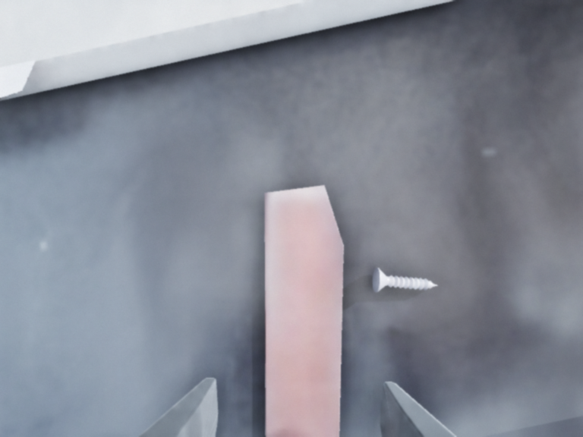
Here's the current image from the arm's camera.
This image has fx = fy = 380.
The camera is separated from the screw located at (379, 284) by 11.5 centimetres.
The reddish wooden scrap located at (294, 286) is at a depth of 12.0 centimetres.
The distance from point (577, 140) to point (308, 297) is 10.2 centimetres.
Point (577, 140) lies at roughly 12.4 centimetres from the camera.
